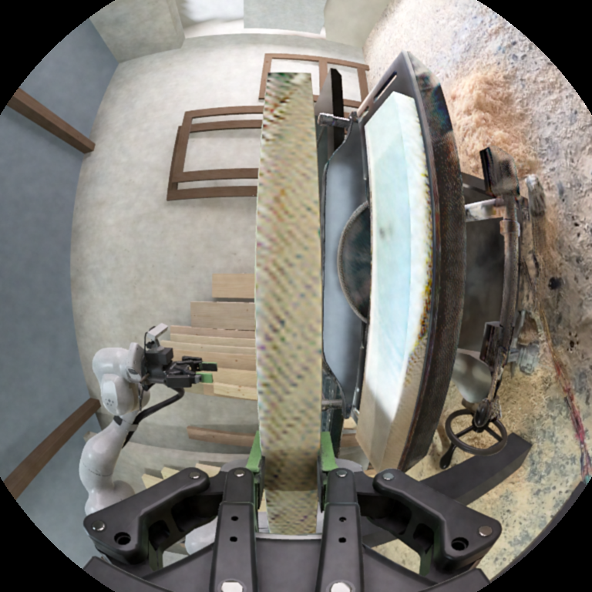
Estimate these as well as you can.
Find out if the long board at (286, 402) is farther than 5.6 centimetres from the camera -> yes
Please compute the straight-line distance between the black handwheel at (445, 459) and the long board at (286, 402). -> 53.5 centimetres
how far is the point at (385, 189) from the point at (373, 370) in real life -> 22.1 centimetres
camera to the black handwheel at (445, 459) distance pls -> 37.1 centimetres
Does the point at (373, 370) or the point at (385, 189) sit farther from the camera? -> the point at (373, 370)
Which lies at the greater depth: the point at (379, 265) or the point at (250, 252)? -> the point at (250, 252)
the depth at the point at (250, 319)? -> 192.6 centimetres
Quick one: depth of the point at (242, 294)? -> 192.2 centimetres
